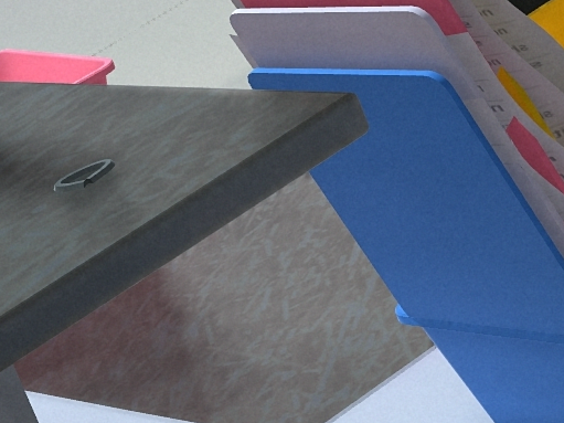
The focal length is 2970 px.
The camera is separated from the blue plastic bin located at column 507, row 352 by 1.2 m.
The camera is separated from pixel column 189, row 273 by 1.6 m.
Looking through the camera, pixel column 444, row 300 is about 1.2 m away.
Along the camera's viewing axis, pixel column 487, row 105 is 1.1 m out.
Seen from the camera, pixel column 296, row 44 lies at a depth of 1.2 m.
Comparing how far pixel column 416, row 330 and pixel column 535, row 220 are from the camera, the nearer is pixel column 535, row 220.
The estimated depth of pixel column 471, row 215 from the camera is 1.2 m.
